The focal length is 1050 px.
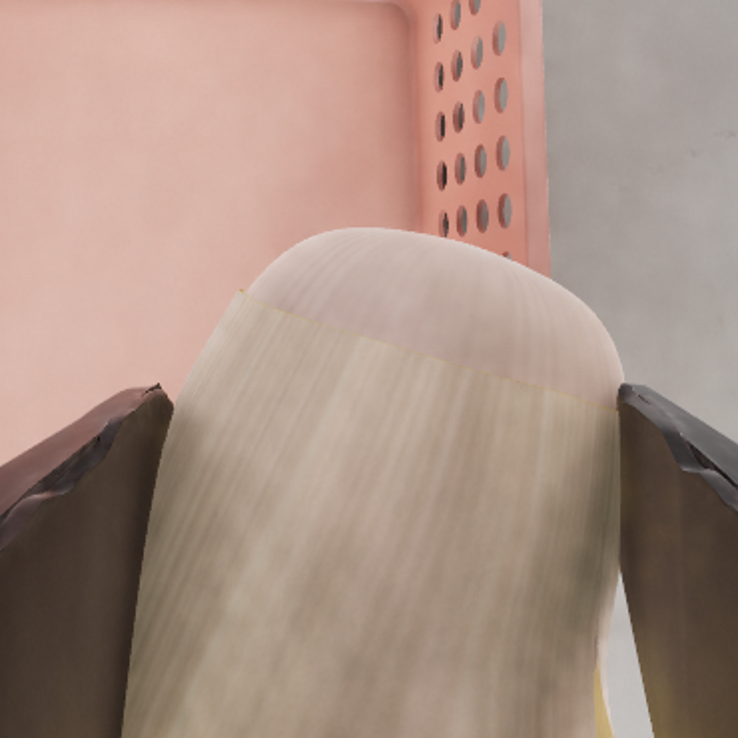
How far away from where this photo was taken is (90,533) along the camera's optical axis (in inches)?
4.50

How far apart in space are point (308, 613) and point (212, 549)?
0.047ft

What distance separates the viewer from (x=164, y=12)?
31.0cm

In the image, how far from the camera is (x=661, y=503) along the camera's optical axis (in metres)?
0.12

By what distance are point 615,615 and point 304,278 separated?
258 mm

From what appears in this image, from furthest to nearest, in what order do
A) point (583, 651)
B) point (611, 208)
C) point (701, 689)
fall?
point (611, 208) > point (583, 651) > point (701, 689)

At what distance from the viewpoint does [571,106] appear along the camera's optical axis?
344 millimetres

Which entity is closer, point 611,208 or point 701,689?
point 701,689

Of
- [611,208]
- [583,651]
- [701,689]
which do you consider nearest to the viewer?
[701,689]

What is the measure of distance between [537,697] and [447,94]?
21.2 cm

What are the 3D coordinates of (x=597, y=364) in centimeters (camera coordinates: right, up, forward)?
(3.0, 0.1, 13.5)

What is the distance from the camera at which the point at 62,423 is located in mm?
312

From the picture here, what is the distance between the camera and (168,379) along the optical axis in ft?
1.04

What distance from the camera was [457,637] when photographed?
12.0 centimetres

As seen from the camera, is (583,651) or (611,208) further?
(611,208)

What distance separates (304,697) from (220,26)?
24.1 cm

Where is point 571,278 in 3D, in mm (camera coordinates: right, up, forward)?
(68, 30, 348)

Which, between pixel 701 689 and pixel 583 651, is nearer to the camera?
pixel 701 689

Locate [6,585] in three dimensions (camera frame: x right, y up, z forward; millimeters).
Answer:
(-30, -18, 92)

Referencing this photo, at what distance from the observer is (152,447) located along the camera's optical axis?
5.45 inches

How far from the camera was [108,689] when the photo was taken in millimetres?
124

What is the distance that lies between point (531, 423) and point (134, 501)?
4.9cm

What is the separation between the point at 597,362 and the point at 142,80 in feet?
0.71
